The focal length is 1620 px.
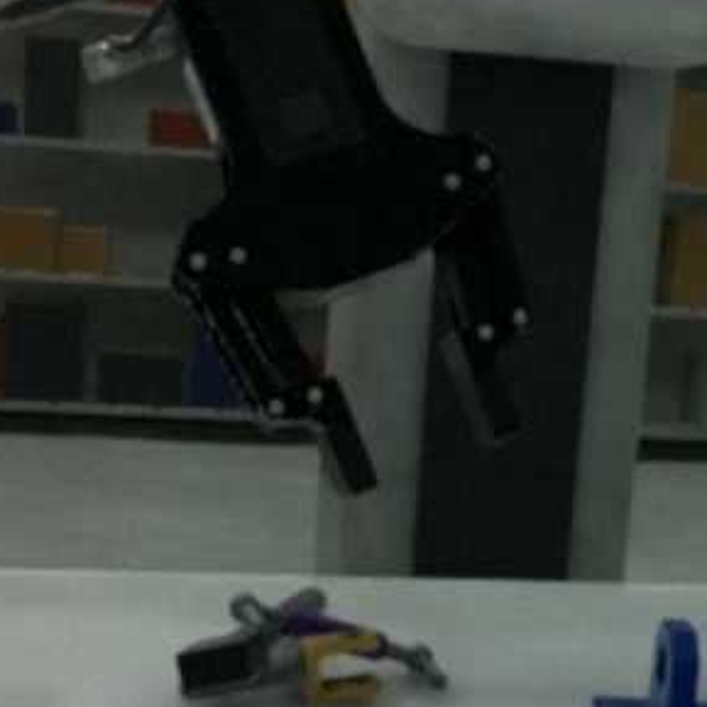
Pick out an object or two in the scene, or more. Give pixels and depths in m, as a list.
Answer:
- forked rod (324, 691): 0.495 m
- shaft (253, 654): 0.471 m

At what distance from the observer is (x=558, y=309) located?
89.5 centimetres

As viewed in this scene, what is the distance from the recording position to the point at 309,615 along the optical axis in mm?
515

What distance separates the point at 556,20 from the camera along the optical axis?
2.356 ft

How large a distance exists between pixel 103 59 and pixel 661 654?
0.224 metres

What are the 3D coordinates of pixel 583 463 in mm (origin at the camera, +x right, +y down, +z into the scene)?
(131, 62, 912)

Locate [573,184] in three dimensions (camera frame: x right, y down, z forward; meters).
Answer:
(0.120, -0.091, 0.888)

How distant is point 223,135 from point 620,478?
54.2 centimetres

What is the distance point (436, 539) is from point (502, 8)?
0.317 meters

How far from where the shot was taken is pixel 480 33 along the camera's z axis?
2.429 feet

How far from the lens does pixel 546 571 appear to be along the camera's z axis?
2.993ft

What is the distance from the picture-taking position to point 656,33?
0.726 meters

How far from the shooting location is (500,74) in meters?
0.877

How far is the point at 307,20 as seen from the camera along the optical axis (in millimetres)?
428
